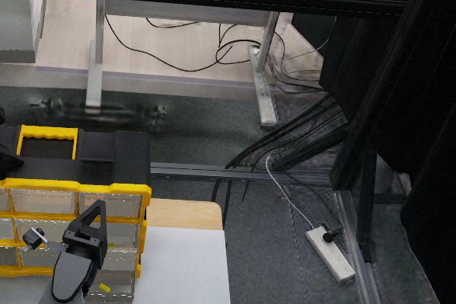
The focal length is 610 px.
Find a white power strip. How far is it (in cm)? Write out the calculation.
Location: (333, 258)
Edges: (312, 229), (347, 279)
Size in pixels = √((347 - 312)² + (279 - 229)²) = 61 px
True size ≈ 22.1 cm
Distance = focal length · true size / size in pixels = 610 · 22.1 / 61 = 221.0 cm
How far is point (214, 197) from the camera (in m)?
2.315
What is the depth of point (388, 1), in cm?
185.4
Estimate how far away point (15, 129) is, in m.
1.161
